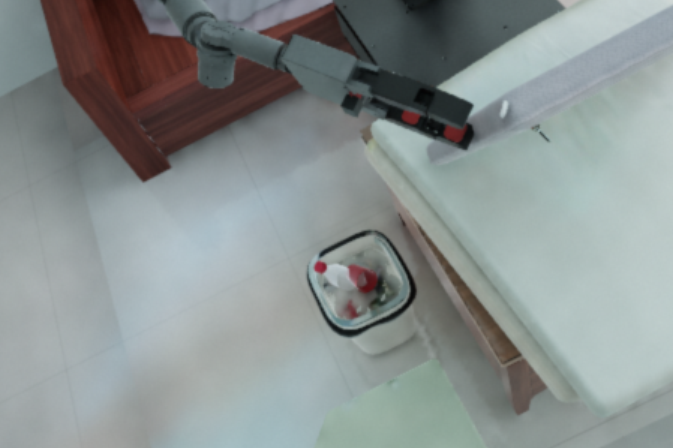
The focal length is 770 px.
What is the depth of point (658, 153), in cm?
155.1
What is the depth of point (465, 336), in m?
2.115
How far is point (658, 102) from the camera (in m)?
1.610
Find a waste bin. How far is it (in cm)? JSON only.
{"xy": [375, 313], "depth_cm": 194.2}
